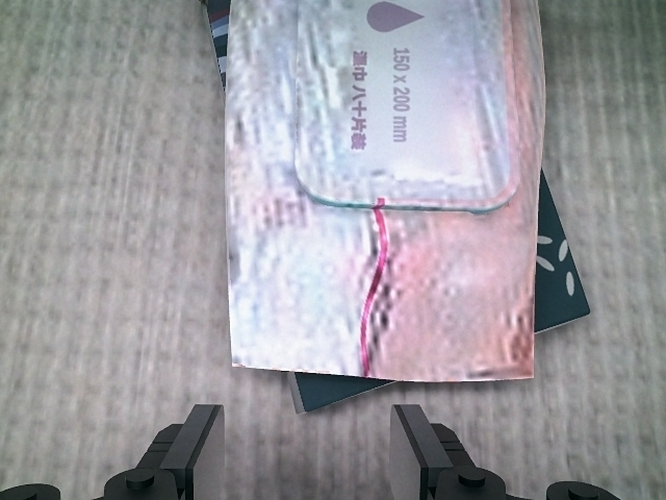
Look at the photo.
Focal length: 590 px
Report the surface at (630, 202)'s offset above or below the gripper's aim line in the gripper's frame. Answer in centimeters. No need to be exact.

up by 6 cm

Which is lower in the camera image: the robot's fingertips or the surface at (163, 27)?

the robot's fingertips

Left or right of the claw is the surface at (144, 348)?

left

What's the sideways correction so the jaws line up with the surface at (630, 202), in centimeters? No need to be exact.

right by 12 cm

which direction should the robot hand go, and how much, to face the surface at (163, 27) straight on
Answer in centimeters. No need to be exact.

left by 6 cm; up by 13 cm

